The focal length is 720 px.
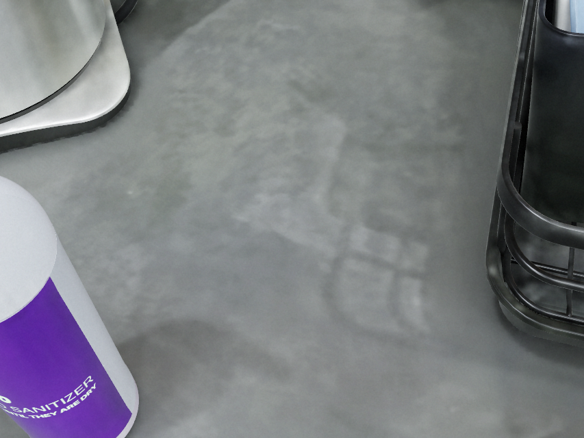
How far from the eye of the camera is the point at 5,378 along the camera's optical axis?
0.228 metres

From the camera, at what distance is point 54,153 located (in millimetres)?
405

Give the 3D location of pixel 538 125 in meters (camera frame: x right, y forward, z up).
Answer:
(0.095, 0.276, 0.036)

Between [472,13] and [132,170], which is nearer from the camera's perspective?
[132,170]

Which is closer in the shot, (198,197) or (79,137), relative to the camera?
(198,197)

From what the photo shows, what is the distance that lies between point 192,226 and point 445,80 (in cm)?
17.8

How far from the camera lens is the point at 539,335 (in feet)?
1.030

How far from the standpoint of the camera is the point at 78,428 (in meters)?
0.277

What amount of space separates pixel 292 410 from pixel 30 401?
118 mm

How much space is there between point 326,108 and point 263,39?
0.071 m

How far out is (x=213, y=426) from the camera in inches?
12.47

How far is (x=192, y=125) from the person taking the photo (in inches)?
16.35

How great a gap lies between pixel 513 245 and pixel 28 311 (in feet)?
0.565

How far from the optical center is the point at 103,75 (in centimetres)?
41.7

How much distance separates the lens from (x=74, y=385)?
0.252 m

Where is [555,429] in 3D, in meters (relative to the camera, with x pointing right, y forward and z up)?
(0.116, 0.313, -0.093)

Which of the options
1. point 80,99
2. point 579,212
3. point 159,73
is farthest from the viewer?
point 159,73

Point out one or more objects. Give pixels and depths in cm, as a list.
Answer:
- black dish rack (548, 228): 22.6 cm
